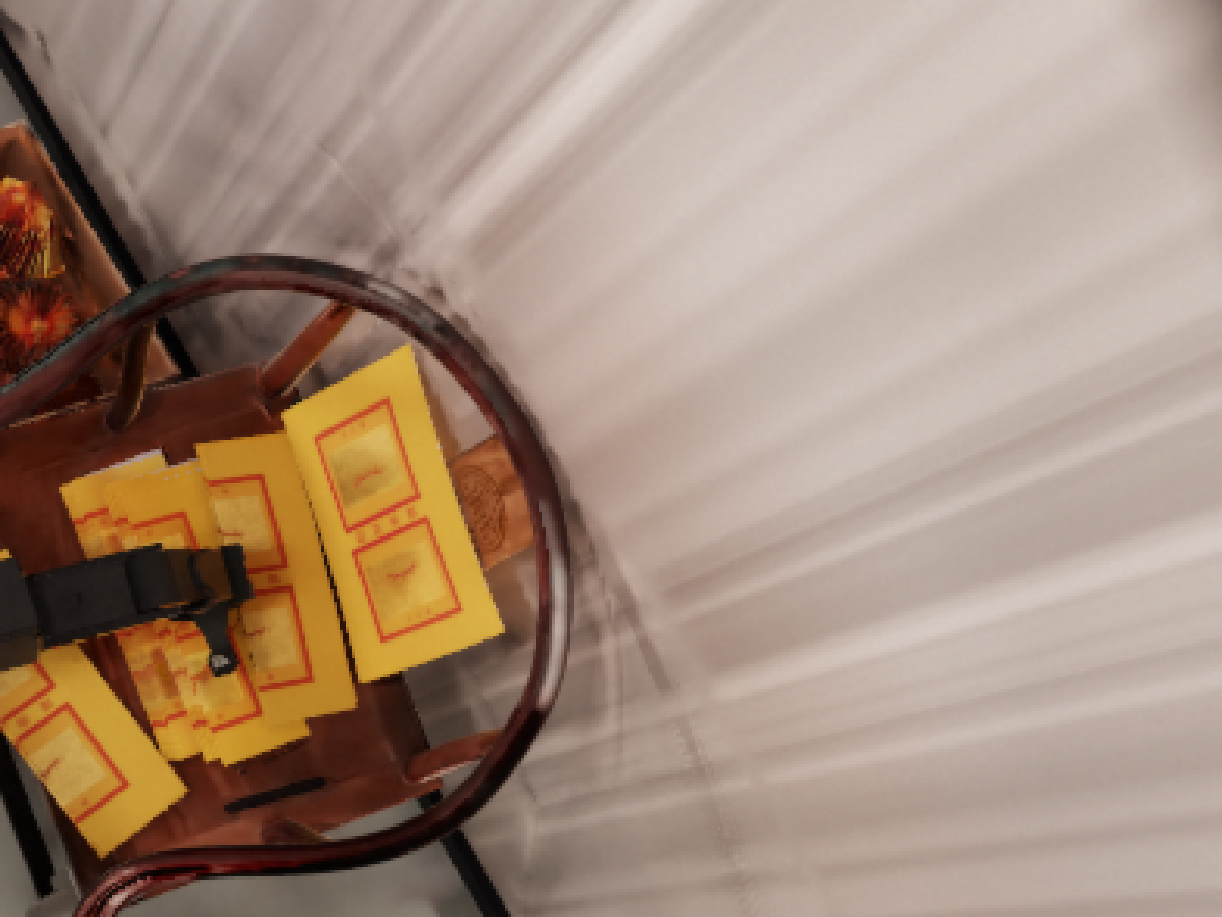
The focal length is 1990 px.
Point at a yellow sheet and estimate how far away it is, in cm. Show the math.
Location: (275, 634)
Edge pixels: (246, 443), (313, 717)
Span in pixels = sqrt((313 - 246)^2 + (717 - 443)^2) = 282 px
Real span: about 33.4 cm
Distance from the camera = focal length * real span / span in pixels = 1990 * 33.4 / 282 = 235.7 cm
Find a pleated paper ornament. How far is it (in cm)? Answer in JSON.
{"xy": [17, 232], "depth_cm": 243.9}
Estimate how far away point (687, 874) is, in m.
2.33
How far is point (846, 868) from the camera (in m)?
2.03
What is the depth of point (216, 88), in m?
2.31
